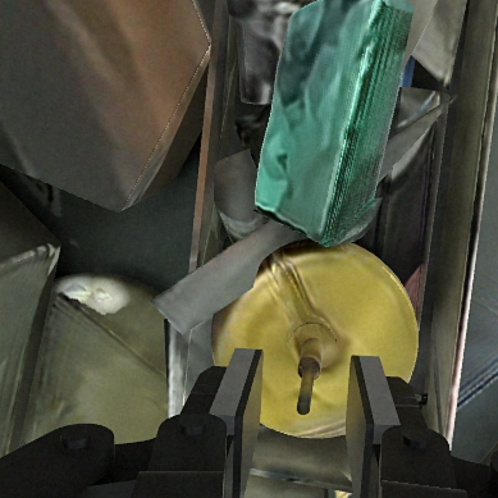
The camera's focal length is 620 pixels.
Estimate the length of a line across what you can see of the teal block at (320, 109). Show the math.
Physical size ≈ 3.4 cm
Edges: (272, 102), (391, 121)
Size in the image = √((391 − 272)² + (121 − 102)²) = 121 px
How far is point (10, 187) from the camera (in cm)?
22.6
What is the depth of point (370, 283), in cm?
17.4
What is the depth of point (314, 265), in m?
0.17
